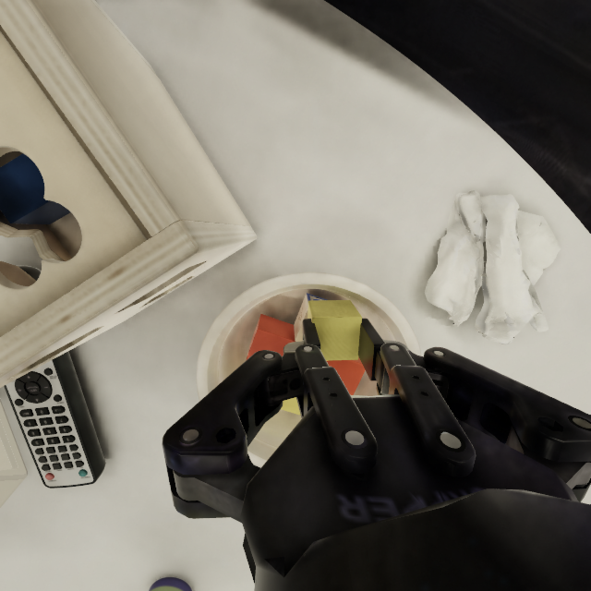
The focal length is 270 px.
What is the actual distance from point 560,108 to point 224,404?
133.9 centimetres

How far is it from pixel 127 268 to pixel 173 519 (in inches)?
13.09

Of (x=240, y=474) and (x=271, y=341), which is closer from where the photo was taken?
(x=240, y=474)

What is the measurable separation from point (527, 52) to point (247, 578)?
1426 millimetres

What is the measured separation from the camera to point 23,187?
6.64 inches

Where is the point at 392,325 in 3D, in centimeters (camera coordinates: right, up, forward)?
(6.5, -2.0, 17.8)

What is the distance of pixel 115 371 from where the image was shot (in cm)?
24.6

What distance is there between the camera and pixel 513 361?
0.25m

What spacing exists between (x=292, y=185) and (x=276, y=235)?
4.1 cm

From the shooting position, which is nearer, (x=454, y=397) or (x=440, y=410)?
(x=440, y=410)

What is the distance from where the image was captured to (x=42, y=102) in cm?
8.1

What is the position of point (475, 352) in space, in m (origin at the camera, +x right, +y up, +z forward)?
(0.165, -0.052, 0.246)

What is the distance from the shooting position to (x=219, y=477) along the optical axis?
0.246 feet

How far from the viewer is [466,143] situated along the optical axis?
0.20 m

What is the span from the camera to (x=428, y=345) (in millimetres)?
244

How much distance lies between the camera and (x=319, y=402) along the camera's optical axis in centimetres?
8.6

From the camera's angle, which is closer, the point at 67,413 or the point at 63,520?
the point at 67,413
